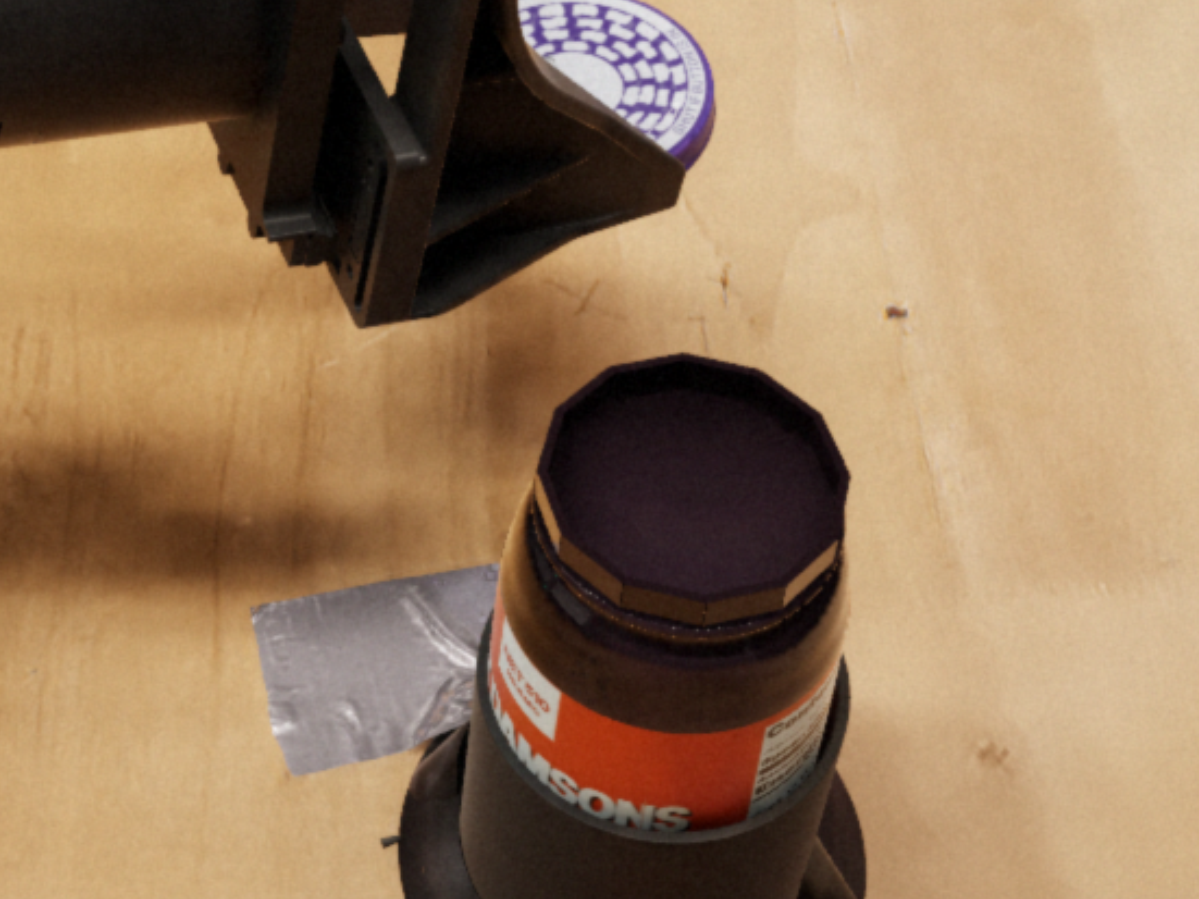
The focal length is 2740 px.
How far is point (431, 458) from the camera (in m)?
0.696
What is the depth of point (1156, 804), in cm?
63.7
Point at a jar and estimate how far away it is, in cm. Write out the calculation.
Location: (632, 610)
Edge pixels: (623, 824), (724, 361)
Span in pixels = sqrt((724 - 623)^2 + (824 - 361)^2) = 474 px
Actual span ≈ 9.4 cm
Distance from the camera = focal length * actual span / span in pixels = 2740 * 9.4 / 474 = 54.3 cm
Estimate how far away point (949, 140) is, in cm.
79.4
